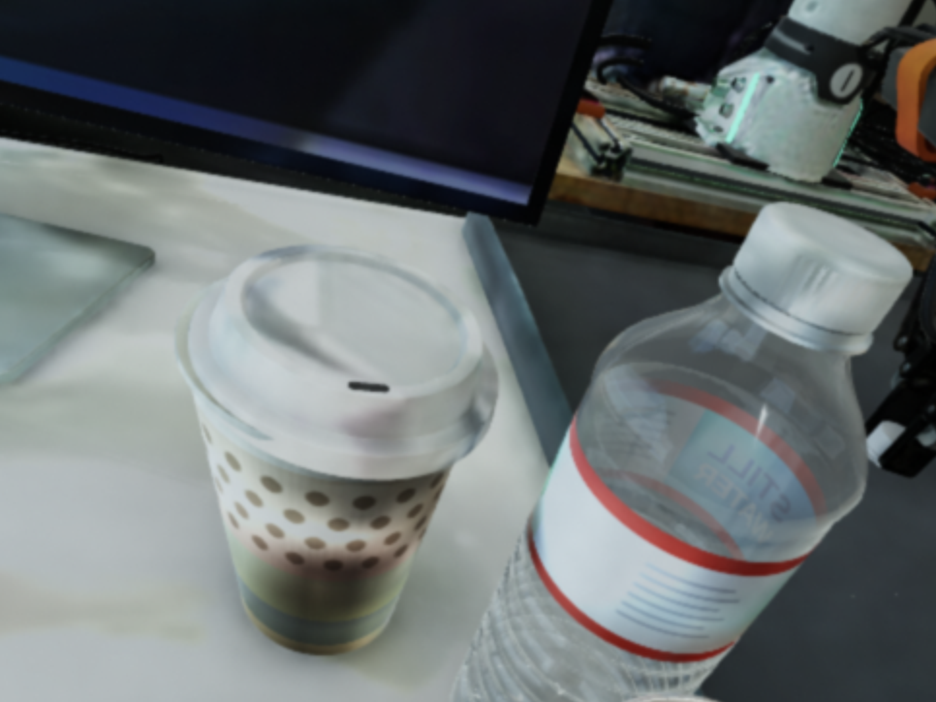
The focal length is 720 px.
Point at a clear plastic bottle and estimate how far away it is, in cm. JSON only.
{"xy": [770, 429], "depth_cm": 13.7}
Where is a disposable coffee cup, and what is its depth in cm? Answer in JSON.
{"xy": [305, 596], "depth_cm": 22.6}
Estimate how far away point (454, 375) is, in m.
0.188
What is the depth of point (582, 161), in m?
0.795
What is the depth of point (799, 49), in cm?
77.7
